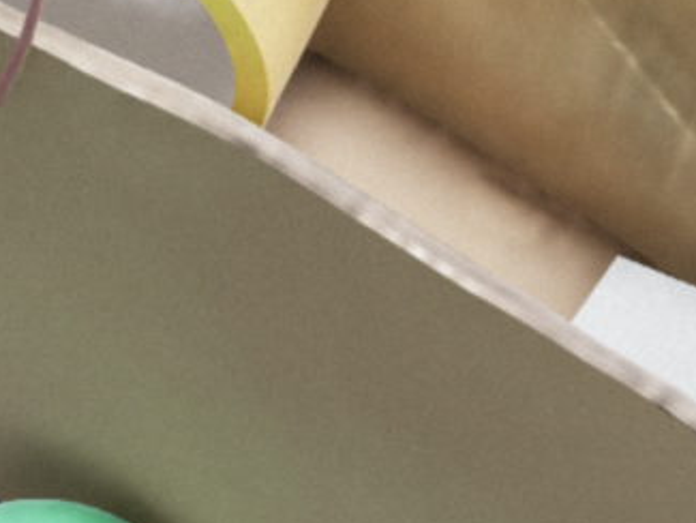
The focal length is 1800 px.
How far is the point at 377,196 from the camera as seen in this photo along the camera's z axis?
42.2 centimetres

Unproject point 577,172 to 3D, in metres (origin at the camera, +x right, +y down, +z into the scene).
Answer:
(0.053, -0.021, 0.415)

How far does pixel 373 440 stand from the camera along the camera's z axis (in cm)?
26.7

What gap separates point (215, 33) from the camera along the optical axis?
427 millimetres

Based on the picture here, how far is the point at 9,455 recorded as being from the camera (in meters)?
0.35

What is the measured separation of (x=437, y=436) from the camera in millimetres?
255

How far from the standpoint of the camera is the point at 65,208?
27.4cm

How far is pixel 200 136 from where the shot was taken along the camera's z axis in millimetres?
236

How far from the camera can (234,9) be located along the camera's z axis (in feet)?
1.17

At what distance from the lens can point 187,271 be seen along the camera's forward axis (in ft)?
0.87
